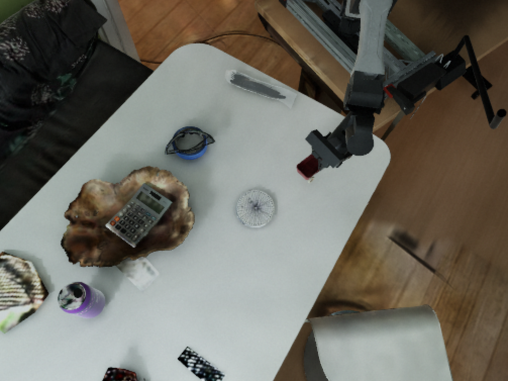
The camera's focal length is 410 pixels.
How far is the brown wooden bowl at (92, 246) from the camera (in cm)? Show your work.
Actual size: about 29.1 cm
Edges: (65, 231), (187, 202)
Size in pixels = sqrt((187 - 65)^2 + (231 - 202)^2) = 125 px
Depth = focal length * actual size / size in pixels = 410 * 29.1 / 125 = 95.4 cm
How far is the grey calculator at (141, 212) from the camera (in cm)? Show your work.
Actual size: about 14.2 cm
Edges: (120, 236), (160, 193)
Size in pixels = sqrt((160 - 120)^2 + (236 - 193)^2) = 59 px
Depth = focal length * actual size / size in pixels = 410 * 14.2 / 59 = 98.7 cm
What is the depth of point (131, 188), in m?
1.07
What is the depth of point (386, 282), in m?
1.78
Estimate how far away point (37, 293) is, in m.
0.96
